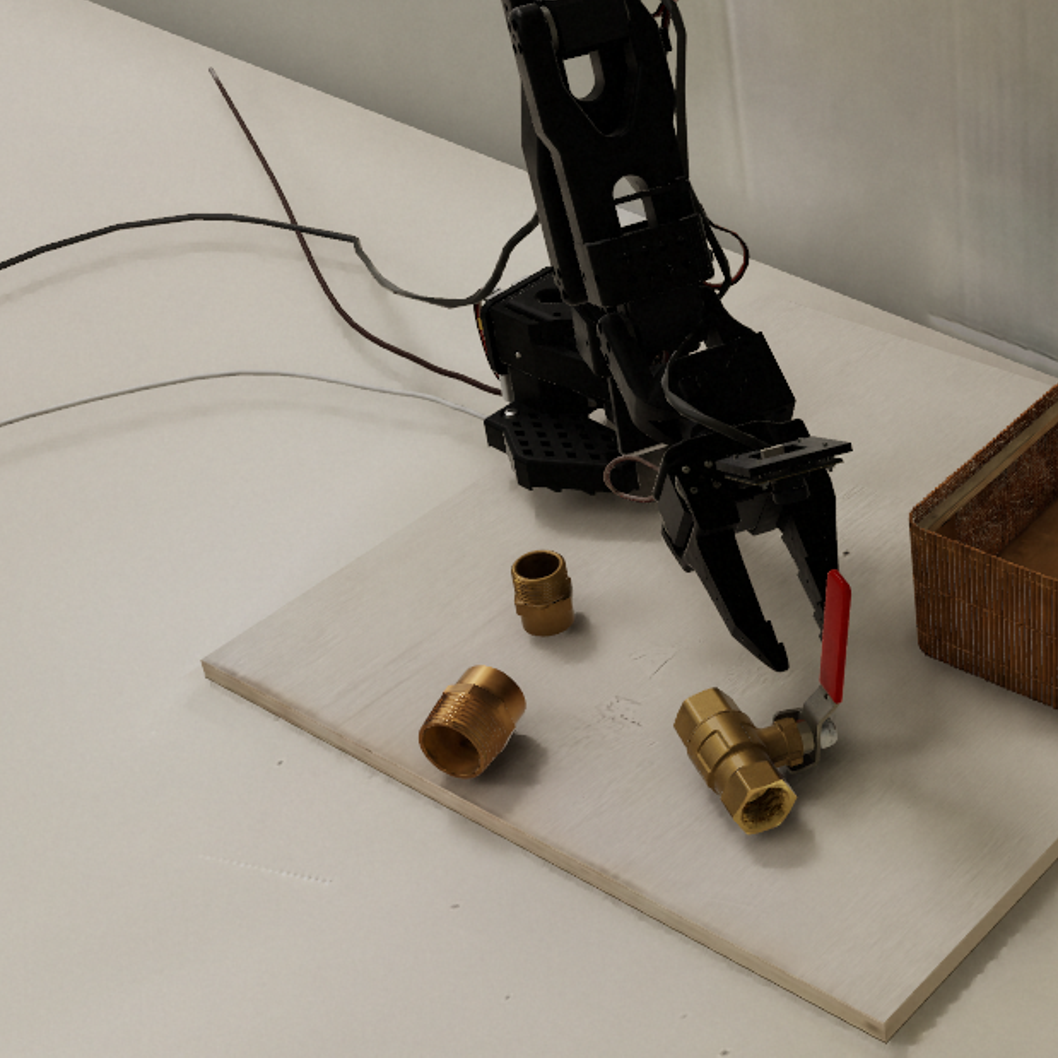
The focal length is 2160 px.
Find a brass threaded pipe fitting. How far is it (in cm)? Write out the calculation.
Location: (467, 725)
Endpoints: (441, 770), (504, 671)
Size in pixels = √((504 − 441)² + (770 − 671)²) = 117 px
Real size ≈ 4.8 cm
Depth = focal length × real size ÷ size in pixels = 2160 × 4.8 ÷ 117 = 88.6 cm
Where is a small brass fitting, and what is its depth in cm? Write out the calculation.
Location: (542, 605)
Endpoints: (538, 550), (548, 635)
Size in pixels = √((548 − 538)² + (635 − 550)²) = 86 px
Real size ≈ 3.9 cm
Depth = focal length × real size ÷ size in pixels = 2160 × 3.9 ÷ 86 = 98.0 cm
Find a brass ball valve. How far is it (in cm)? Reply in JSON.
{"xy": [749, 751], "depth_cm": 86.1}
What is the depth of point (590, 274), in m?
0.926
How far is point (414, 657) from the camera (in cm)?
97.0
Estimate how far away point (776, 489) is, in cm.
84.4
